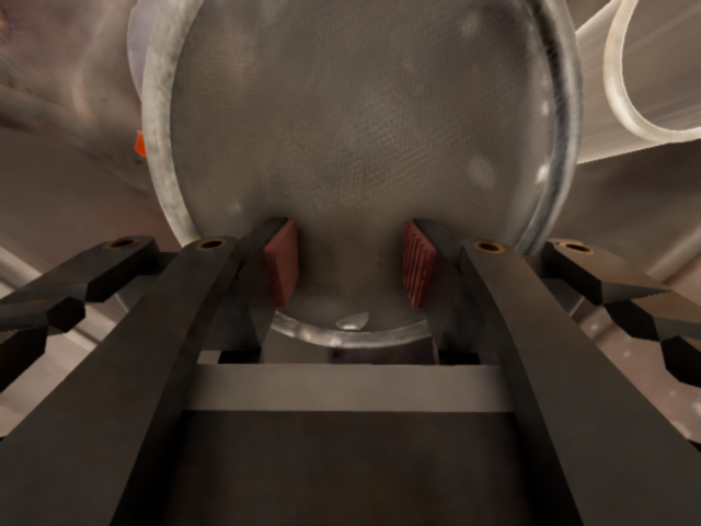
<question>Quick one: the spot at pixel (241,12) or the spot at pixel (390,444), which is farther out from the camera?</question>
<answer>spot at pixel (241,12)</answer>
<question>From where this photo was taken, how far away is the spot at pixel (358,308)? (in cm) Just the number.</question>
<answer>8.6</answer>
<question>Give the depth of the spot at pixel (360,56) relative to the camera. (in cm) Just the number.</question>
<answer>6.8</answer>
<question>depth check: the spot at pixel (496,399) vs the spot at pixel (194,3), which is farther</question>
<answer>spot at pixel (194,3)</answer>
